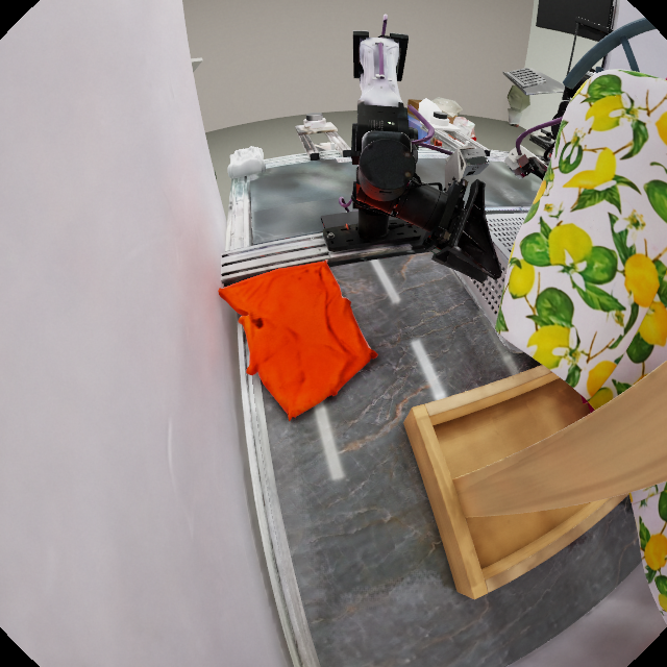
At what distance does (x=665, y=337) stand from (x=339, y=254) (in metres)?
0.545

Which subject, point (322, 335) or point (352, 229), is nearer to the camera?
point (322, 335)

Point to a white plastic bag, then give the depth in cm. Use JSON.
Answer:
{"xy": [253, 161], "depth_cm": 79.4}

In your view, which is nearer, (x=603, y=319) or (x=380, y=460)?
(x=603, y=319)

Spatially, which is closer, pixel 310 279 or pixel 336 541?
pixel 336 541

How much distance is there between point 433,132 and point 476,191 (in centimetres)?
8.6

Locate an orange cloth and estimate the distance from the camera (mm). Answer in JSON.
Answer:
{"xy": [282, 335], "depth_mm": 451}

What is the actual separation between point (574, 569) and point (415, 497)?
0.275 metres

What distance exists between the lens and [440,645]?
20.6cm

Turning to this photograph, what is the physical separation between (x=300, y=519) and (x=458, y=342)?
0.345m

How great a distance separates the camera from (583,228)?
4.25 inches

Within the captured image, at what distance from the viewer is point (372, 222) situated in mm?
553

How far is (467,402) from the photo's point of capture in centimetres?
34.1

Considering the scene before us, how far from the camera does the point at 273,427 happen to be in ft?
1.270

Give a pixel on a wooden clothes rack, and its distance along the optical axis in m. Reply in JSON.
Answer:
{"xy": [561, 472], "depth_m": 0.129}

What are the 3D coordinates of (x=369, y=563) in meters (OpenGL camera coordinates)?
(0.041, -0.264, -0.282)

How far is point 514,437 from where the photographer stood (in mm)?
355

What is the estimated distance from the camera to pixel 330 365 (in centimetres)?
42.0

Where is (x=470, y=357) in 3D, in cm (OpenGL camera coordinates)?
(21.2, -3.8, -44.1)

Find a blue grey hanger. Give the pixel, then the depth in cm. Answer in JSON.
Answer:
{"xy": [567, 82], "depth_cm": 10.8}

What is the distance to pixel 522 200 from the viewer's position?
747 mm
